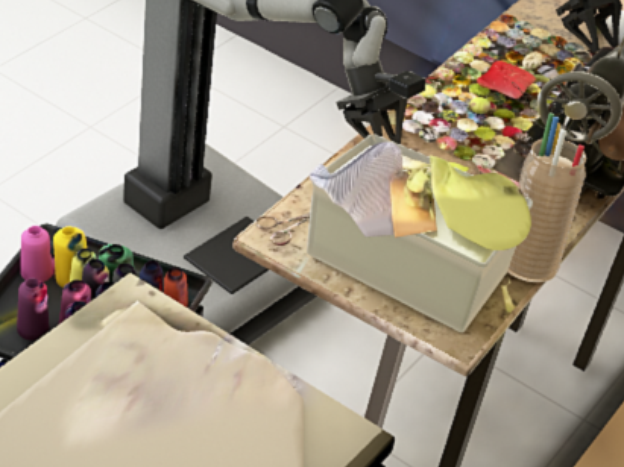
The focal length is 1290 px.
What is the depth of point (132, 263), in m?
2.05
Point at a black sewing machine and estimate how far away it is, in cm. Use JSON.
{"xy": [588, 125], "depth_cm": 198.1}
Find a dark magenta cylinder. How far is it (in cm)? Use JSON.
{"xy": [37, 313], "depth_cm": 197.2}
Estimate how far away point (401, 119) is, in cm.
206.7
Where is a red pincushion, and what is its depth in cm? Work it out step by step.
Location: (503, 75)
Endpoints: (487, 72), (528, 87)
Apparent size = √((528 - 487)² + (87 - 72)²) = 44 px
True size ≈ 7.7 cm
Depth = focal length · true size / apparent size = 1290 · 7.7 / 44 = 225.8 cm
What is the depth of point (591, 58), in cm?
229.4
